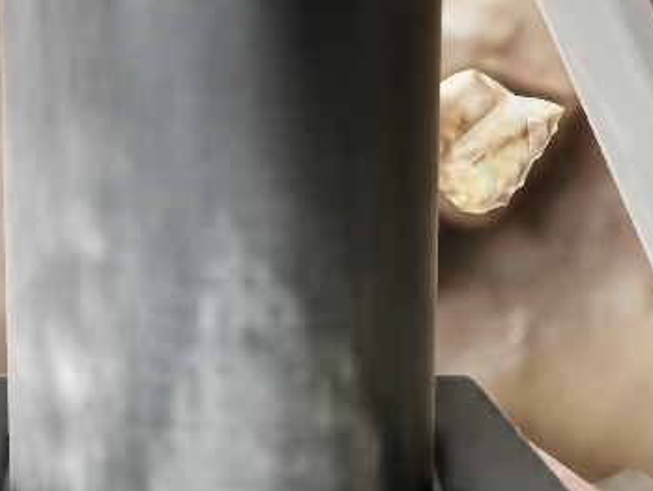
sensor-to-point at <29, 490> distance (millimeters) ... 82
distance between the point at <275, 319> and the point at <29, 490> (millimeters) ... 19
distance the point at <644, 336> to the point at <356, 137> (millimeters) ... 361
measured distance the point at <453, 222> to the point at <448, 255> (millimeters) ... 10
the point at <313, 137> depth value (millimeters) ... 75
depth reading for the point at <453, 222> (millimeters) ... 402
